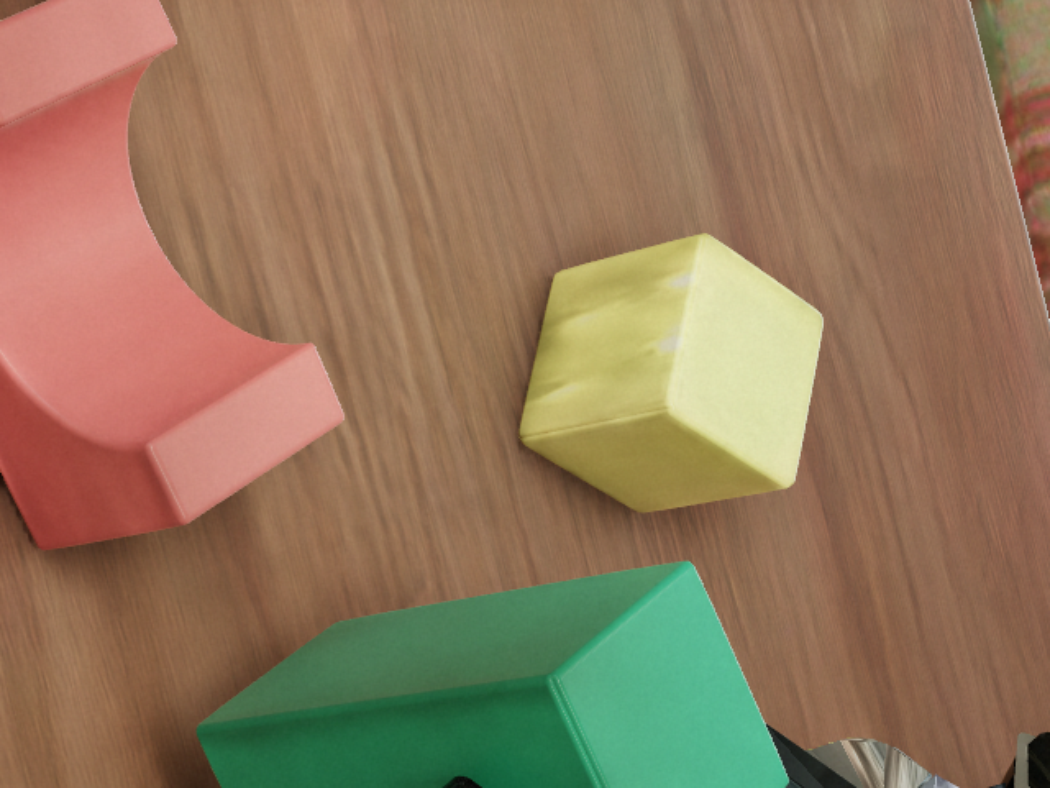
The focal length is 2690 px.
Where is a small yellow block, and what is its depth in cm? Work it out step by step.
Position in the image: (691, 391)
Edge pixels: (538, 345), (810, 400)
Span in the image = √((810 − 538)² + (400 − 345)²) = 278 px
Physical span ≈ 4.0 cm
Distance from the camera = focal length × physical span ÷ span in the image = 2690 × 4.0 ÷ 278 = 38.7 cm
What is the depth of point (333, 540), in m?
0.361
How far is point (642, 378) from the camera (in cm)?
37.3
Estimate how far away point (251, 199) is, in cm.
35.9
